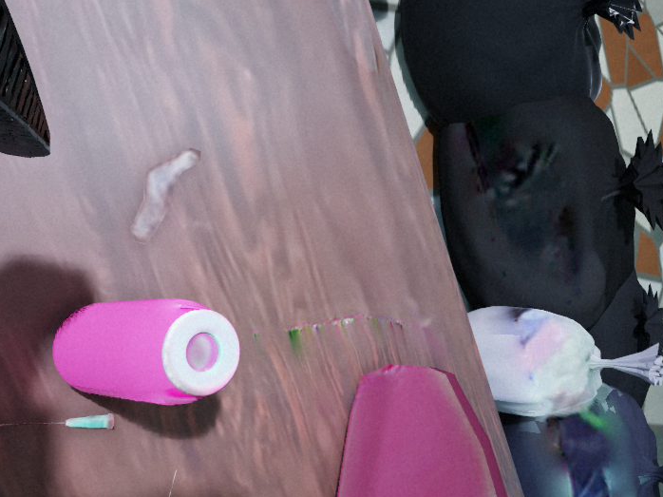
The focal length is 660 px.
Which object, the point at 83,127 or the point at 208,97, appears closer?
the point at 83,127

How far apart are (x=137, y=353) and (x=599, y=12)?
53.05 inches

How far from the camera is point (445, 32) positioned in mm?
1339

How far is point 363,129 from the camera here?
1.454 ft

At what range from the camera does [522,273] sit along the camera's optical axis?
133.8 centimetres

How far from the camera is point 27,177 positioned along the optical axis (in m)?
0.298

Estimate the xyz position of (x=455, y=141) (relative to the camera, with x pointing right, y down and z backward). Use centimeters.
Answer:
(27.2, -23.5, -144.2)

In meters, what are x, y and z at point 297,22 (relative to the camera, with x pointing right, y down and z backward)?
(-0.021, -0.142, -0.414)

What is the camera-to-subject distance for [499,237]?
133.9cm

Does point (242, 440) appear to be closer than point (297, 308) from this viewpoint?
Yes

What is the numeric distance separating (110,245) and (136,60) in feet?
0.320

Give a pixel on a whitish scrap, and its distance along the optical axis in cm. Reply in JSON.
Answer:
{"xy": [163, 183], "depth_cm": 33.8}

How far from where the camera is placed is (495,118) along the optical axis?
54.12 inches

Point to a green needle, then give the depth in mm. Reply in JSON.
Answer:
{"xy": [98, 423], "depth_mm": 302}

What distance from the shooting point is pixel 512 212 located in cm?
131.7

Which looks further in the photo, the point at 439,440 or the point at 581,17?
the point at 581,17

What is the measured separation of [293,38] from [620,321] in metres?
1.525

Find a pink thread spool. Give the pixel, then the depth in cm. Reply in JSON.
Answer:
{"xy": [187, 356], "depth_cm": 22.9}

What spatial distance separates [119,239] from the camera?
1.062ft

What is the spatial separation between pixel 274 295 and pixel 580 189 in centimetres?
110.5
